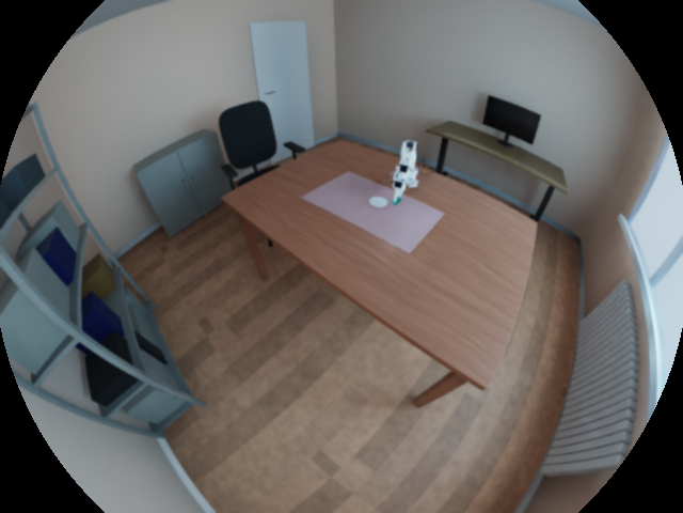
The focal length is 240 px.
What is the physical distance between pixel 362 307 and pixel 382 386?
2.485 ft

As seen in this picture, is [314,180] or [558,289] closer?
[314,180]

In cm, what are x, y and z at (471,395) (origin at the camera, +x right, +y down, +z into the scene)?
(77.1, 82.8, 111.6)

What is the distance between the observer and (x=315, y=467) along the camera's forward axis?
90.1cm

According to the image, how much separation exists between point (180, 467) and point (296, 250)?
4.813 ft

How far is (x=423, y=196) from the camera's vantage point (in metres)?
1.166

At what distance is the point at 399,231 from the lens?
3.203 feet

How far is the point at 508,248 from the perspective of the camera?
899mm

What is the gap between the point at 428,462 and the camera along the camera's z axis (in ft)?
2.900

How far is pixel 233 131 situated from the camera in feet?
5.418

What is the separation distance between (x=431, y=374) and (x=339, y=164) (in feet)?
4.604

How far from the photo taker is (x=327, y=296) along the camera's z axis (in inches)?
65.23

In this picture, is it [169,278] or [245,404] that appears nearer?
[245,404]

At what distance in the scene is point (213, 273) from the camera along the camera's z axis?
1819mm

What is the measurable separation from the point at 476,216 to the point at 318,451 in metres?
1.456

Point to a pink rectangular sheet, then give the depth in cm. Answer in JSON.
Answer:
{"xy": [407, 223], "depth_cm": 100.9}

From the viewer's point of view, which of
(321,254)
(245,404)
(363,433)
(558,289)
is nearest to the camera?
(321,254)

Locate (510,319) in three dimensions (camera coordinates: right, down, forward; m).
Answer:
(0.585, 0.216, 0.669)
